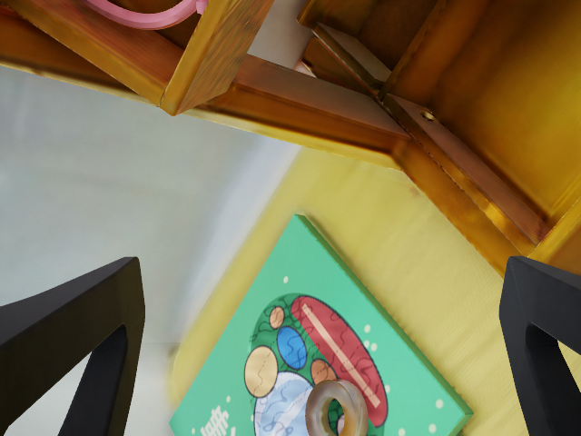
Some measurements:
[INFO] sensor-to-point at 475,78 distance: 15 in.
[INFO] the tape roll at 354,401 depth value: 16 in.
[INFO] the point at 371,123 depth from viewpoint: 14 in.
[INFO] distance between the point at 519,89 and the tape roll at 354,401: 8 in.
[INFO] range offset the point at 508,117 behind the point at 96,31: 5 in.
